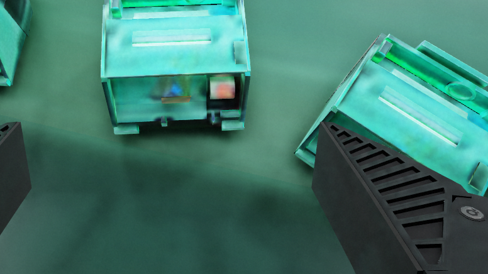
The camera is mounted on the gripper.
Question: Right or left: which way to slide the gripper toward pixel (352, 128)?
Answer: right

Question: side-to-side offset of pixel (90, 109) from fingertips
I need it in inches. Count right as positive.
Answer: -2.0

Question: How far ahead, along the approach direction, is the green module at (182, 78) from the gripper fingers? I need it in inches.
Answer: 1.6

Question: How far does the hand have to reach forward to get level with pixel (352, 128)? I need it in inches.
Answer: 1.0

Question: left/right + up/down from the tool axis to the green module at (182, 78)
I need it in inches. Positive means right and down.
Answer: [0.1, -0.2]

Question: How much approach distance remains between the fingertips and pixel (90, 109)? I need it in inches.
Answer: 2.6

